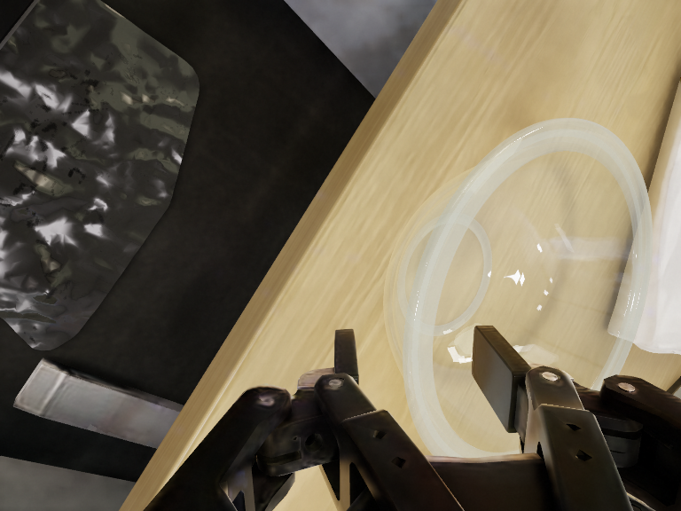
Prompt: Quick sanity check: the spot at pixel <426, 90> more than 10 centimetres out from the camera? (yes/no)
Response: yes

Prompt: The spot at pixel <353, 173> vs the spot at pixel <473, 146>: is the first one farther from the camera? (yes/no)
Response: no

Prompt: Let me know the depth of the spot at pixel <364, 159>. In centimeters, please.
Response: 22.6 centimetres

